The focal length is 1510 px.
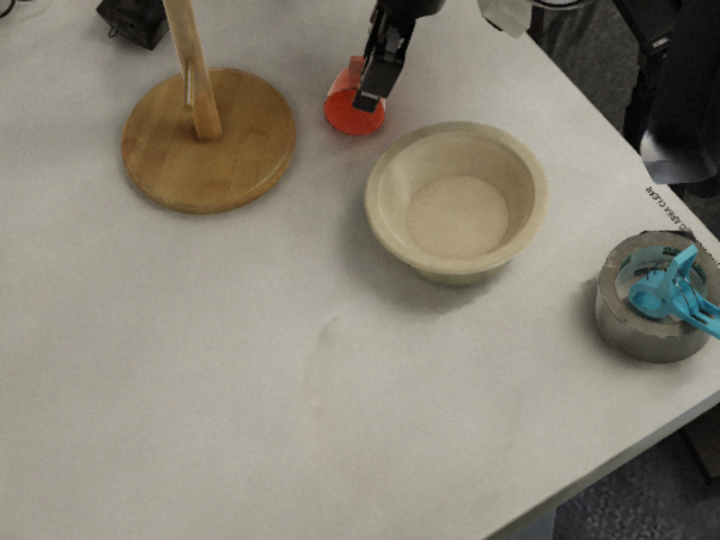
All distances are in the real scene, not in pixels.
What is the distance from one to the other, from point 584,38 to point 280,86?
1.05m

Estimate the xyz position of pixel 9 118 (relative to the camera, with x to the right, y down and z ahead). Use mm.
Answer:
(-337, -145, 1455)

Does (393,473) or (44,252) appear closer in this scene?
(393,473)

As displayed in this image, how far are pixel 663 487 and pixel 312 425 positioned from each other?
2.852 ft

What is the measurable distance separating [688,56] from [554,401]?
0.53 metres

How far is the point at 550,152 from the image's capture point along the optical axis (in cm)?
139.5

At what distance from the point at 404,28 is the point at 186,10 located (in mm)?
186

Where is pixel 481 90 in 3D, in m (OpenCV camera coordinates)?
(0.115, -0.170, 1.437)

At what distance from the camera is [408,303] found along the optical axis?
1.32 m

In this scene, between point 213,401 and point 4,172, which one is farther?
point 4,172

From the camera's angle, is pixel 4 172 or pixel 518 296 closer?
pixel 518 296

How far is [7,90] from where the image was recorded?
4.832 feet

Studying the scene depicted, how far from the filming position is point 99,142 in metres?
1.43

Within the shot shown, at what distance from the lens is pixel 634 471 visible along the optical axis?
201.4 cm

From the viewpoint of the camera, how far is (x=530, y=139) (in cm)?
140.4

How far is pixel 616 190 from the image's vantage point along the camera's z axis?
1.37 m

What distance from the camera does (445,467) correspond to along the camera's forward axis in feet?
4.07
